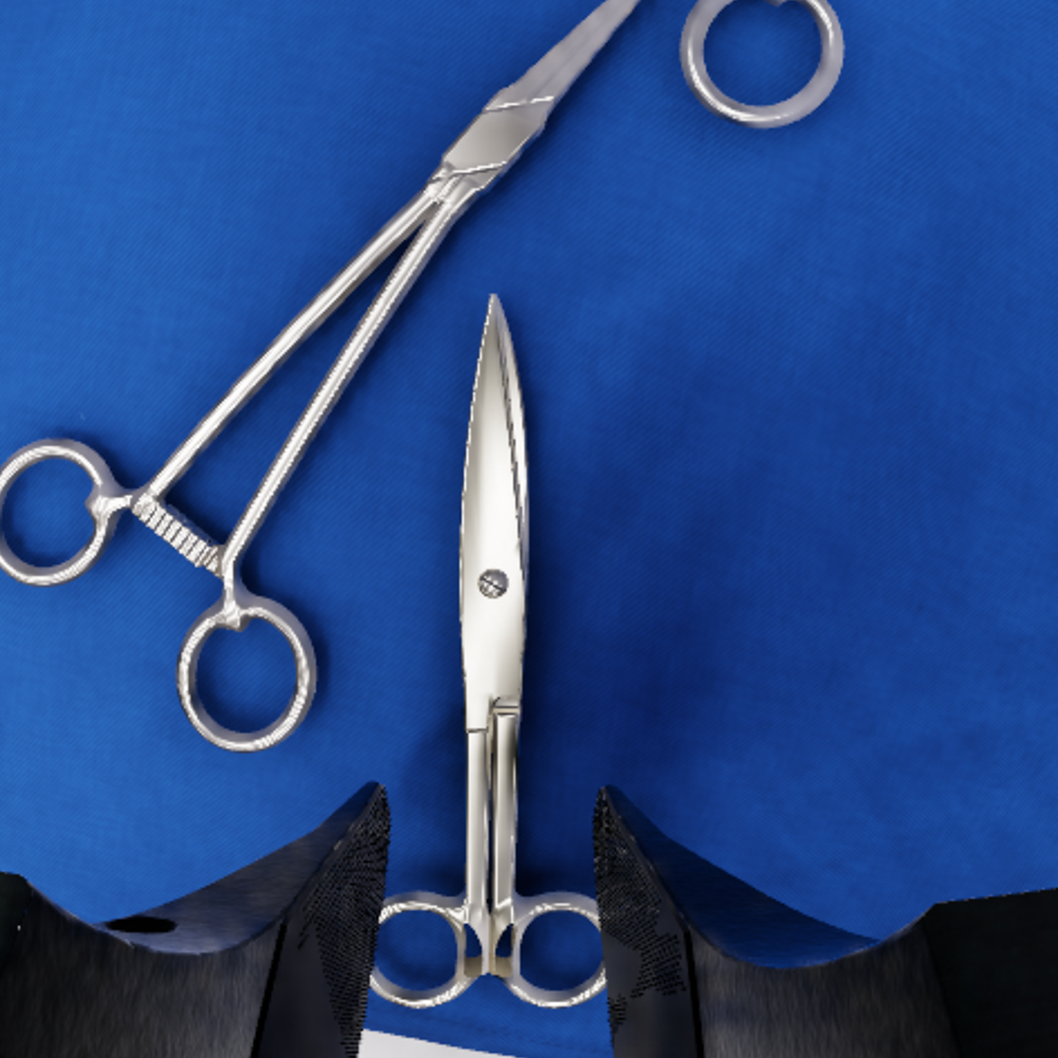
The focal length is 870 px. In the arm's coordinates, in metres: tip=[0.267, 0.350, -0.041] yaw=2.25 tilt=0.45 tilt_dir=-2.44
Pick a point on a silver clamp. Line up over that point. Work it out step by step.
Silver clamp: at (487, 155)
Spot straight below the gripper: (492, 740)
Error right in the picture: about -0.001 m
Error up in the picture: about 0.101 m
Picture right, in the arm's axes = (cos(yaw), sin(yaw)) = (cos(2.25), sin(2.25)) = (-0.628, 0.778)
Picture up, in the arm's axes = (-sin(yaw), cos(yaw)) = (-0.778, -0.628)
Move = error right * picture right + error up * picture up = -0.001 * (-0.628, 0.778) + 0.101 * (-0.778, -0.628) = (-0.078, -0.064) m
New position = tip + move = (0.267, 0.350) + (-0.078, -0.064) = (0.189, 0.286) m
Distance to move = sqrt((-0.078)^2 + (-0.064)^2) = 0.101 m
Lined up already (within 0.02 m)? 0.101 >= 0.02, so no
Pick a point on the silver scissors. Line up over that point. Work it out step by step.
Silver scissors: at (492, 660)
Spot straight below the gripper: (492, 740)
Error right in the picture: about 0.001 m
Error up in the picture: about 0.019 m
Picture right, in the arm's axes = (cos(yaw), sin(yaw)) = (cos(2.25), sin(2.25)) = (-0.628, 0.778)
Picture up, in the arm's axes = (-sin(yaw), cos(yaw)) = (-0.778, -0.628)
Move = error right * picture right + error up * picture up = 0.001 * (-0.628, 0.778) + 0.019 * (-0.778, -0.628) = (-0.015, -0.011) m
New position = tip + move = (0.267, 0.350) + (-0.015, -0.011) = (0.252, 0.339) m
Distance to move = sqrt((-0.015)^2 + (-0.011)^2) = 0.019 m
Lined up already (within 0.02 m)? 0.019 < 0.02, so yes
